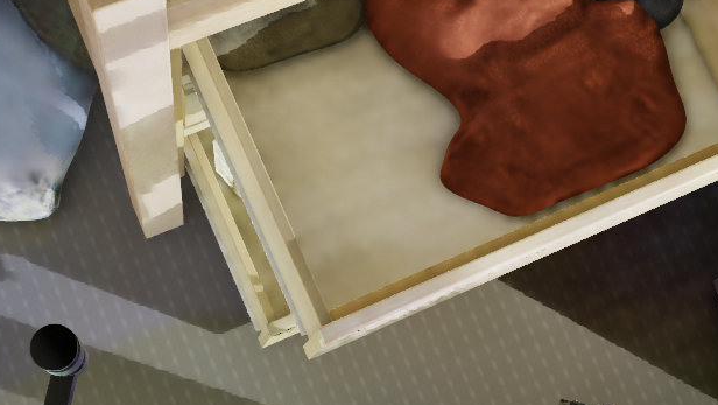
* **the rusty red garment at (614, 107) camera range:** 1.5 m.
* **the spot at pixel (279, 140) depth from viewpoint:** 1.5 m.
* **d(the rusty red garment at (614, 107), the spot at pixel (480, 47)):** 0.2 m.
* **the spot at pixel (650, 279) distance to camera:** 2.1 m.
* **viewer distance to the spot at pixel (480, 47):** 1.5 m.
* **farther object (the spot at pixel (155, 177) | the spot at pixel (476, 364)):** The spot at pixel (476, 364).
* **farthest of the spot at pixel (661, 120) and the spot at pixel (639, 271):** The spot at pixel (639, 271).
